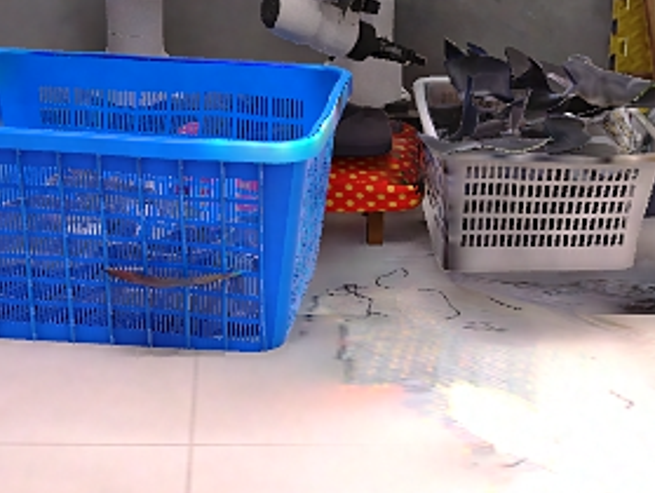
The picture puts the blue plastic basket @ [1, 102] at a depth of 3.77 m.
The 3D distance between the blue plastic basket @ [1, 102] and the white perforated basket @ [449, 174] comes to 0.83 m.
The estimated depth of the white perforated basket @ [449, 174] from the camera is 3.71 m.
